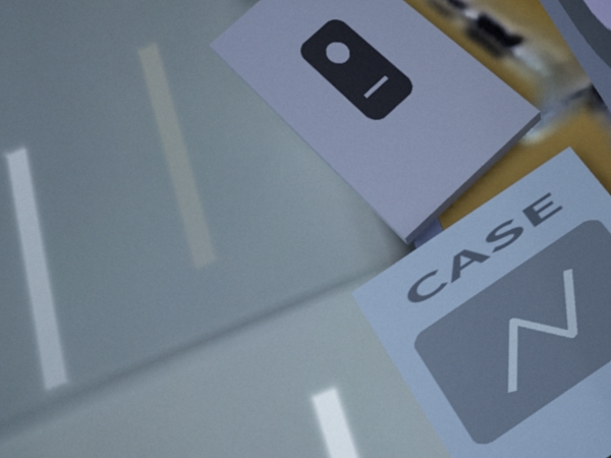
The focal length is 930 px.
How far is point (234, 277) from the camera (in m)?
0.58
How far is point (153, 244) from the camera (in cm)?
60.1
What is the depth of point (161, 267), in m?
0.59
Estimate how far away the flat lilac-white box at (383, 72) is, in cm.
54.3
